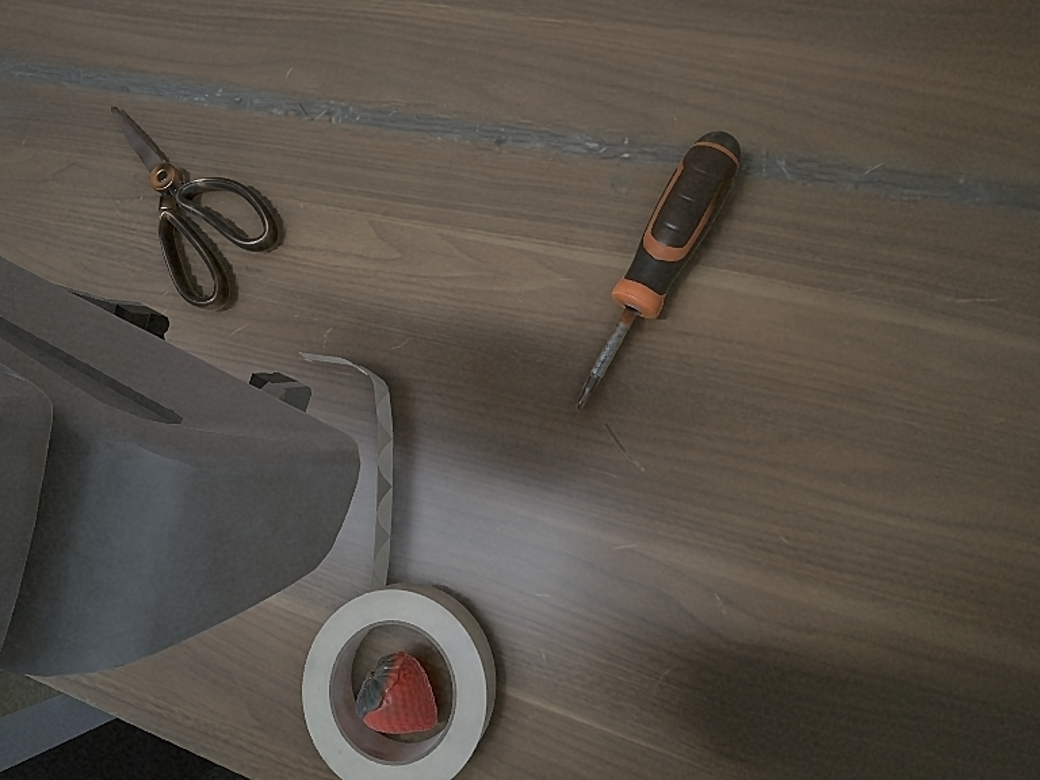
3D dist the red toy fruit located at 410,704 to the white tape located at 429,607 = 5.3 cm
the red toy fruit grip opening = 4.3 cm
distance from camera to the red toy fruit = 32.8 cm
